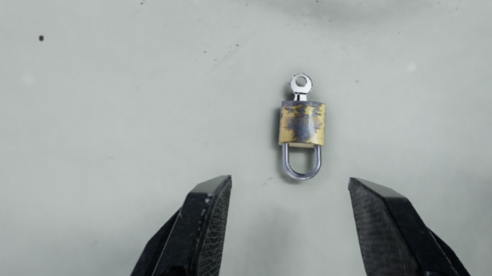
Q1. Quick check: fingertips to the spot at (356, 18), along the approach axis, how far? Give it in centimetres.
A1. approximately 10.2 centimeters

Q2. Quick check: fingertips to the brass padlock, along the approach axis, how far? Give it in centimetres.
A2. approximately 4.9 centimeters

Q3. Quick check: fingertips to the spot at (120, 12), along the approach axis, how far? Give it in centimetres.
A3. approximately 9.2 centimeters

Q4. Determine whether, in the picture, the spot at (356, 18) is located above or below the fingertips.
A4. above

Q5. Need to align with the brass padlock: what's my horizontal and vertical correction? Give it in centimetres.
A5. 1.1 centimeters to the right / 0.9 centimeters up

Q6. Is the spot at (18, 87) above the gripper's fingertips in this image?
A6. yes

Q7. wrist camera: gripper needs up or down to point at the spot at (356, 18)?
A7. up

